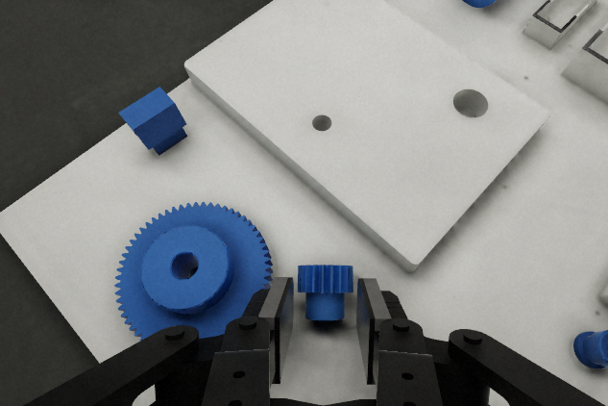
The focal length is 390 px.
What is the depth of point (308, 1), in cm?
21.3
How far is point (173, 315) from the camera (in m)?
0.152
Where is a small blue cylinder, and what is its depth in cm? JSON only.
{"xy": [594, 357], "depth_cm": 14.8}
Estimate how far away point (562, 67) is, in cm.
21.6
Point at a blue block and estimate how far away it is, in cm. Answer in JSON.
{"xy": [154, 129], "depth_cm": 17.3}
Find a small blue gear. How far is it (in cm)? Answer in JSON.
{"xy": [314, 279], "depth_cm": 14.6}
